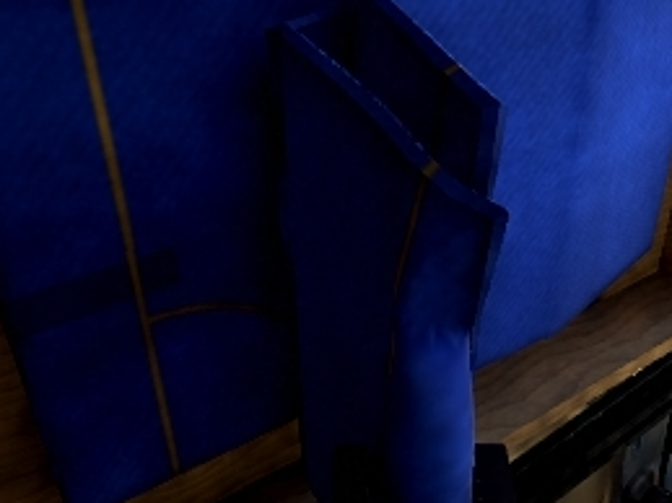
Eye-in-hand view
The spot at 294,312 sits 8 inches from the camera.
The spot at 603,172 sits 10 inches from the camera.
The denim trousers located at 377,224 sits 5 inches from the camera.
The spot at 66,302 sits 7 inches from the camera.
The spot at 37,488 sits 8 inches from the camera.
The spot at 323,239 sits 6 inches from the camera.
